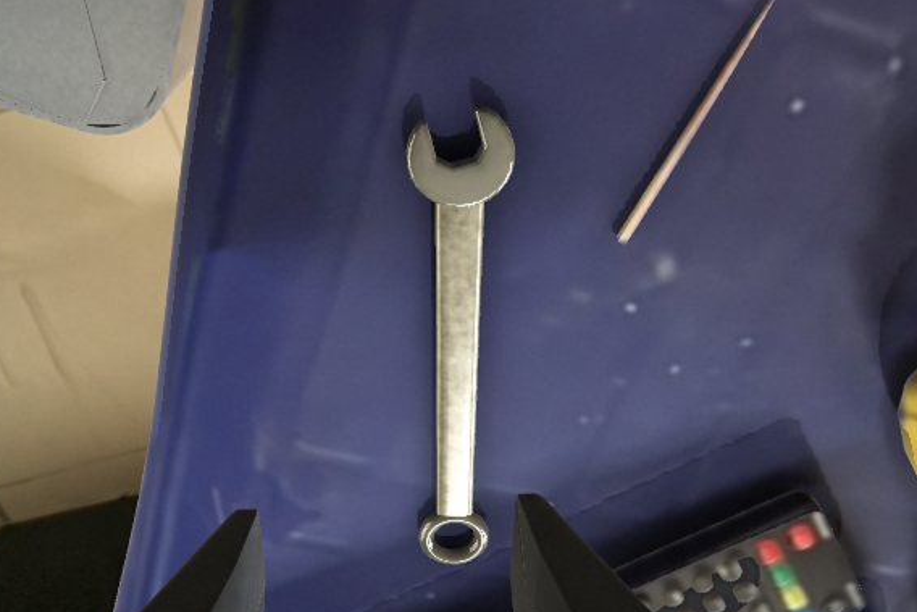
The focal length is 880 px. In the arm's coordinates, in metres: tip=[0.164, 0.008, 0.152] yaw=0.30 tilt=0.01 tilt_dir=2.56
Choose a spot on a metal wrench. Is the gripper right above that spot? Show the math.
Metal wrench: pixel (462, 194)
Spot straight below the gripper: (392, 242)
Gap right in the picture ≈ 0.015 m
Gap up in the picture ≈ 0.013 m
Picture right, in the arm's axes = (cos(yaw), sin(yaw)) = (cos(0.30), sin(0.30)) = (0.955, 0.296)
Picture up, in the arm's axes = (-sin(yaw), cos(yaw)) = (-0.296, 0.955)
Move = gap right × picture right + gap up × picture up = 0.015 × (0.955, 0.296) + 0.013 × (-0.296, 0.955) = (0.010, 0.017) m
New position = tip + move = (0.164, 0.008) + (0.010, 0.017) = (0.174, 0.025) m
Distance to move = √(0.010² + 0.017²) = 0.01972 m
Lined up (within 0.02 m)? 0.01972 < 0.02, so yes
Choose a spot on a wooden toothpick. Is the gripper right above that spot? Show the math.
Wooden toothpick: pixel (685, 138)
Spot straight below the gripper: (392, 242)
Gap right in the picture ≈ 0.061 m
Gap up in the picture ≈ 0.025 m
Picture right, in the arm's axes = (cos(yaw), sin(yaw)) = (cos(0.30), sin(0.30)) = (0.955, 0.296)
Picture up, in the arm's axes = (-sin(yaw), cos(yaw)) = (-0.296, 0.955)
Move = gap right × picture right + gap up × picture up = 0.061 × (0.955, 0.296) + 0.025 × (-0.296, 0.955) = (0.051, 0.042) m
New position = tip + move = (0.164, 0.008) + (0.051, 0.042) = (0.215, 0.050) m
Distance to move = √(0.051² + 0.042²) = 0.066 m
Lined up (within 0.02 m)? 0.066 ≥ 0.02, so no
